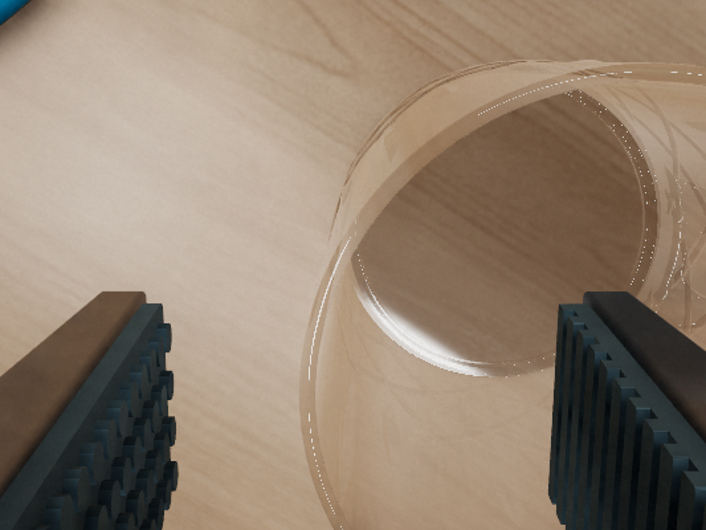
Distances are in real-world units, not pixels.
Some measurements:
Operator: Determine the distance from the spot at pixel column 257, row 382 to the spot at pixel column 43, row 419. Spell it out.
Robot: Fifteen centimetres
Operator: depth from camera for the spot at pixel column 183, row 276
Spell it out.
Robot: Twenty-one centimetres
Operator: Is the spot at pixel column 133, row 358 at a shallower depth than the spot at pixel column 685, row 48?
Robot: Yes
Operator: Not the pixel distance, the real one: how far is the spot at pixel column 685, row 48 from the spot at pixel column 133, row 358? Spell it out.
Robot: Fifteen centimetres
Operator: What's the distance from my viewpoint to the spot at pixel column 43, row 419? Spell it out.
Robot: Seven centimetres
